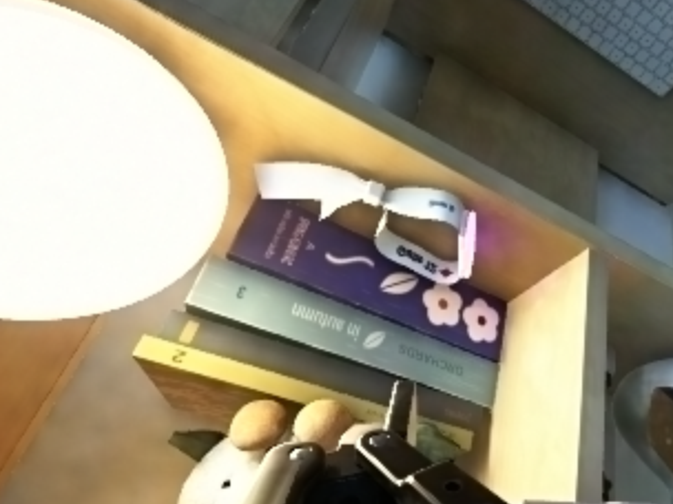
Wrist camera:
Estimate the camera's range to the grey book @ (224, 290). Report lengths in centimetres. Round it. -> 28 cm
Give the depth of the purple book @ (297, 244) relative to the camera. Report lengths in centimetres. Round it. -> 29 cm
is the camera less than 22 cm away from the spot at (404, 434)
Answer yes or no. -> yes
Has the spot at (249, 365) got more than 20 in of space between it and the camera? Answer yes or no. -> no
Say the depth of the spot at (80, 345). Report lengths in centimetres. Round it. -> 38 cm
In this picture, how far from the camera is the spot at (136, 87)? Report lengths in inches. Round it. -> 9 in
